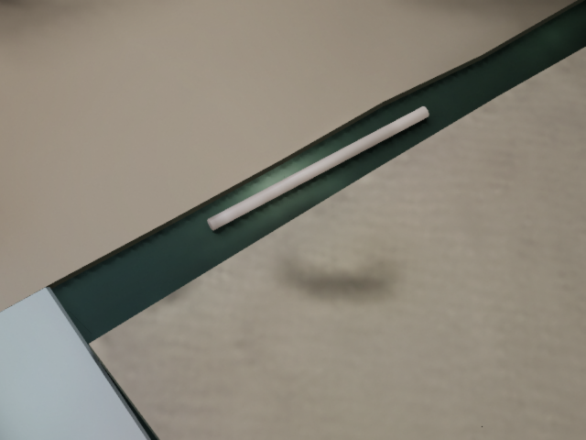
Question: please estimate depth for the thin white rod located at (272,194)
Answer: The thin white rod located at (272,194) sits about 0.39 metres away.

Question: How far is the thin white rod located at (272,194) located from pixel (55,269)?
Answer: About 0.08 metres apart.

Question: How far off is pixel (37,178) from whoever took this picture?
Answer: Somewhere near 0.40 metres.

